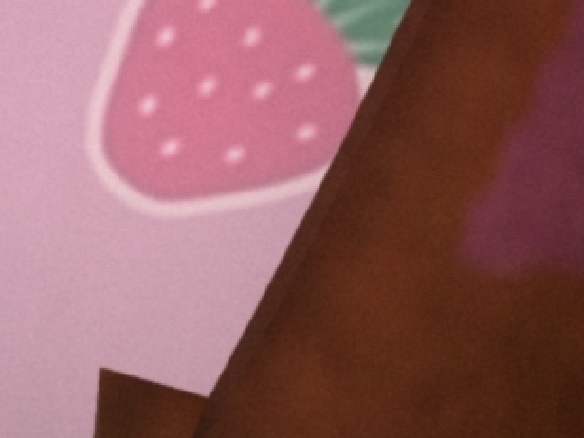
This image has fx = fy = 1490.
Distance, pixel (573, 179) to pixel (304, 33) in cm? Tell me briefly.
=> Estimated: 29.6 centimeters.
What's the z-distance of pixel (493, 433) from the camera in cm? Tell me briefly.
=> Approximately 8.9 centimeters.
Check whether the distance from the camera to pixel (109, 69) exceeds 72 centimeters.
=> No
What's the depth to pixel (484, 201) in cm? Tell me briefly.
=> Approximately 9.1 centimeters.
Compute the depth of pixel (484, 76) in camera coordinates. Use cm. Tell me briefly.
=> About 9.1 centimeters.
Estimate, in the real 3D scene, the distance from pixel (493, 433) to pixel (484, 76). Use cm. Tell me briefly.
=> Around 2.1 centimeters, point to point.
